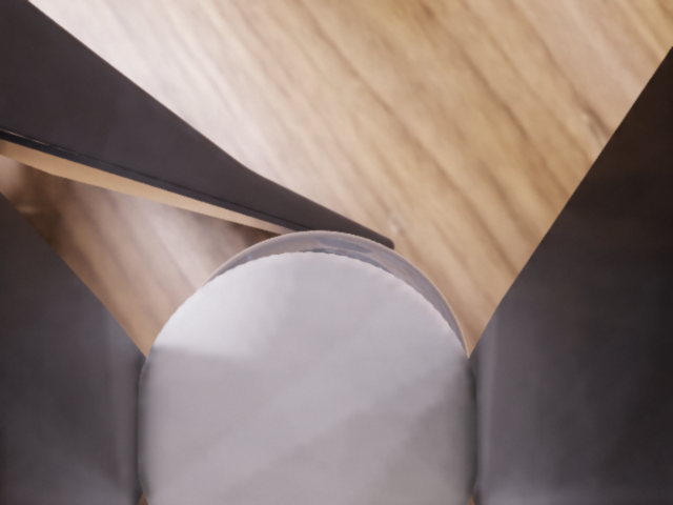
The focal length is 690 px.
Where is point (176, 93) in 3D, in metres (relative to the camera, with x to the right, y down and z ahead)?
(-0.036, -0.036, 0.158)

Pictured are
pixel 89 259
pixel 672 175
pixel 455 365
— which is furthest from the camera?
pixel 89 259

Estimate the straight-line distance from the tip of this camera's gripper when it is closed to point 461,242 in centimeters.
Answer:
8.6

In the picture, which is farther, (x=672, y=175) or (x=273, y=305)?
(x=273, y=305)

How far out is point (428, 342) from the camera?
0.072m

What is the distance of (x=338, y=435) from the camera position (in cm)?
7.2

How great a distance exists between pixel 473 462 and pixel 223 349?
0.028m

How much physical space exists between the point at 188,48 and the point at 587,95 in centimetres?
9.2

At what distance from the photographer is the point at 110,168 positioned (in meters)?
0.091

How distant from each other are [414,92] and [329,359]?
0.329 ft

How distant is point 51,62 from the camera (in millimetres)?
83

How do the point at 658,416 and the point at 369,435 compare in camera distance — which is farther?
the point at 369,435

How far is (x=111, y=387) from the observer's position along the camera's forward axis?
65 millimetres

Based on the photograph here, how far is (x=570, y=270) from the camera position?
0.150 feet

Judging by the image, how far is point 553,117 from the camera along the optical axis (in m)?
0.159

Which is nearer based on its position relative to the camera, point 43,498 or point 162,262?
point 43,498

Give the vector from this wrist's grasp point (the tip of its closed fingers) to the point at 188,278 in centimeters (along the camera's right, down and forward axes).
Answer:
(-2.9, -1.2, 7.6)

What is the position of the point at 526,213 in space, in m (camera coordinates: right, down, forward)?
(0.043, -0.009, 0.158)

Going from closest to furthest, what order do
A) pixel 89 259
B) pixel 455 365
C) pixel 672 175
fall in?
pixel 672 175 < pixel 455 365 < pixel 89 259

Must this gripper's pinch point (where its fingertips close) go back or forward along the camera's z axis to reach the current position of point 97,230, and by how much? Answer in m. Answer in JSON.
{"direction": "forward", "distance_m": 0.076}

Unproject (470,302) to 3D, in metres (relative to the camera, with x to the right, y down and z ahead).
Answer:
(0.030, 0.011, 0.157)

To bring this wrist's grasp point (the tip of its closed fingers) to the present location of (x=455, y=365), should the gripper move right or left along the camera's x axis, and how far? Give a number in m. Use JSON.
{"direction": "right", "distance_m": 0.017}

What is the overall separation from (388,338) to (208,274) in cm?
9.1

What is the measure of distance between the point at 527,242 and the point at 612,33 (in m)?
0.052

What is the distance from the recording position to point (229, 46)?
0.159m

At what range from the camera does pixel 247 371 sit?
0.073m
